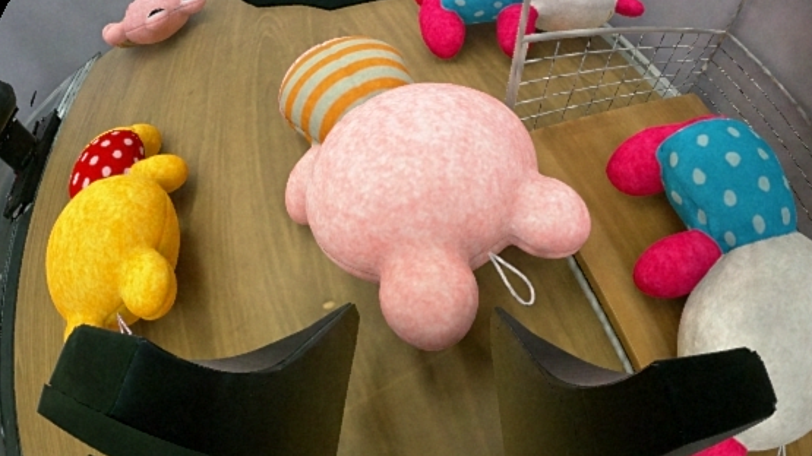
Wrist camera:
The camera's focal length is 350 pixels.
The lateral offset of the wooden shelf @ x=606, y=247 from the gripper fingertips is 0.093 m to the right.
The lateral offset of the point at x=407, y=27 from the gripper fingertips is 0.027 m to the left.
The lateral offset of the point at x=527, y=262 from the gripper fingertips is 0.053 m to the right.
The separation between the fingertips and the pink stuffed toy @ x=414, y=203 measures 0.044 m.
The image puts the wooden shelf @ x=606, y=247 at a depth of 0.171 m.
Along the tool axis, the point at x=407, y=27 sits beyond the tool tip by 0.261 m.
